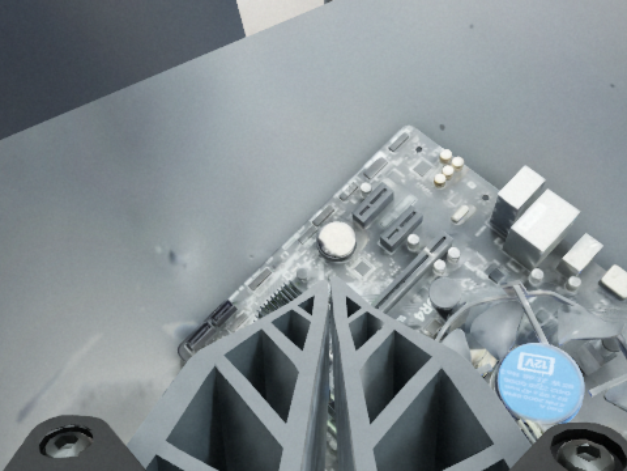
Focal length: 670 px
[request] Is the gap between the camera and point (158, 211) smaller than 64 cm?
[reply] Yes.
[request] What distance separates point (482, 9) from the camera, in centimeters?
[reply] 43.9
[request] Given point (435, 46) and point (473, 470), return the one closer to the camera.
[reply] point (473, 470)
